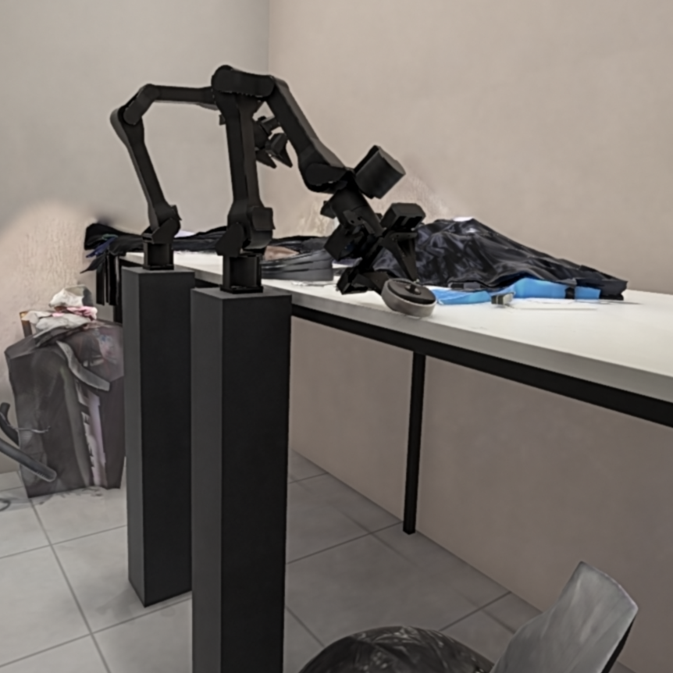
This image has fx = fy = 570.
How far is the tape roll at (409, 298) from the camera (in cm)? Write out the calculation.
Physical size: about 8.1 cm
Edge pixels: (382, 289), (434, 307)
Size in pixels = sqrt((434 - 382)^2 + (307 - 289)^2) = 55 px
Depth = focal length * physical size / size in pixels = 570 * 8.1 / 55 = 83.9 cm
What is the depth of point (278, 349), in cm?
105.6
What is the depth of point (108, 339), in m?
2.011
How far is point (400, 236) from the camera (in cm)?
85.0
